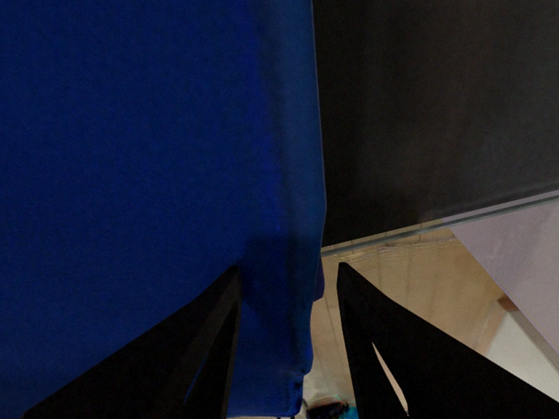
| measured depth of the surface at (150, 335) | 6.1 centimeters |
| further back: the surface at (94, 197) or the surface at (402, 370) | the surface at (94, 197) |
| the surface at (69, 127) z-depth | 7.1 centimeters |
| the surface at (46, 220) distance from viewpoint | 9.3 centimeters |
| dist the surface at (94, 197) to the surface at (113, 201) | 0.6 centimeters |
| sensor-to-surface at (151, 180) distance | 8.1 centimeters |
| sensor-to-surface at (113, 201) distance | 8.8 centimeters |
